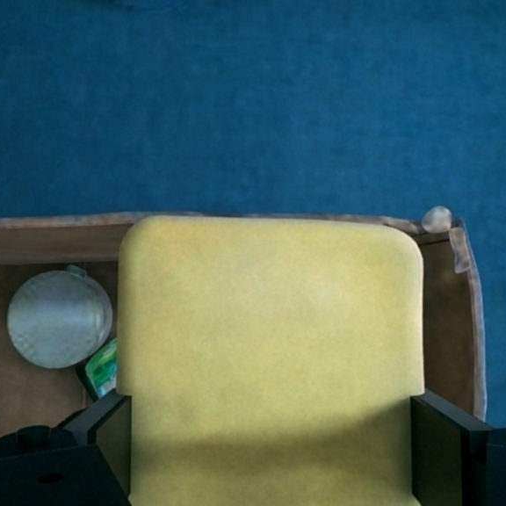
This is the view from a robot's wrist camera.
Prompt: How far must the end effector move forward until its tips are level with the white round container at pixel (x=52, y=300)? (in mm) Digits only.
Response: 149

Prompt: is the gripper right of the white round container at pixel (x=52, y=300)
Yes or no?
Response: Yes.

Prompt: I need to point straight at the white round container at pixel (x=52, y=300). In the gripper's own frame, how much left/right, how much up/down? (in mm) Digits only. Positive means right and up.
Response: (-119, 26)

